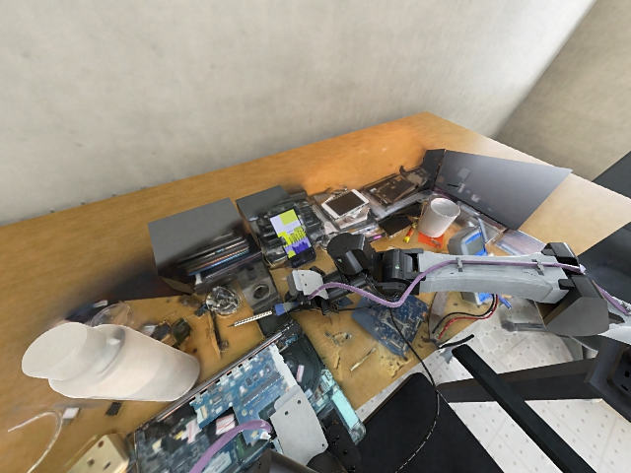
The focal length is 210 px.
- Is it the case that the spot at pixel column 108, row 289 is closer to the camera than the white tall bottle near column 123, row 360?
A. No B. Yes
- A.
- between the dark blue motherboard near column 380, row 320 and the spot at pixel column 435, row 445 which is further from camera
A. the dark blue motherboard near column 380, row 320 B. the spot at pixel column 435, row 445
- B.
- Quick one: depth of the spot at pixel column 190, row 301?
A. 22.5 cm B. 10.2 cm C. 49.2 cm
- C.
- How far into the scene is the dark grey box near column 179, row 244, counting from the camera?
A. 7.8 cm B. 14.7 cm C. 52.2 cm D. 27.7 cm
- C.
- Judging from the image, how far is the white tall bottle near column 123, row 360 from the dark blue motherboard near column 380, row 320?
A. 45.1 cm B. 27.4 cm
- A.
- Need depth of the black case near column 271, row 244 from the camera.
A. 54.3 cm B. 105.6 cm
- A.
